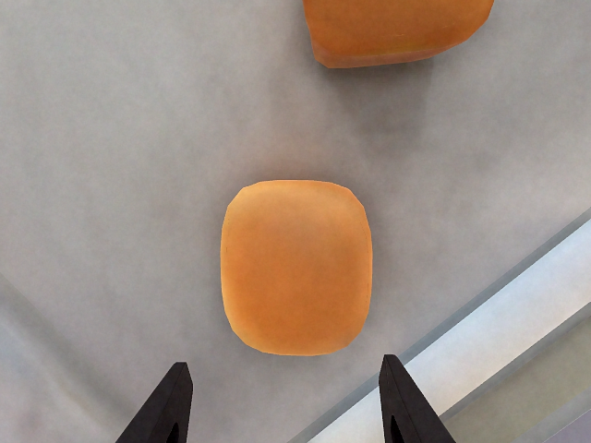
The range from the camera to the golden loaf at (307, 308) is 112mm.
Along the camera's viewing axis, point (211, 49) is 150mm out.
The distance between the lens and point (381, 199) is 159mm.
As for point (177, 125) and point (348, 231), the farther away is point (177, 125).
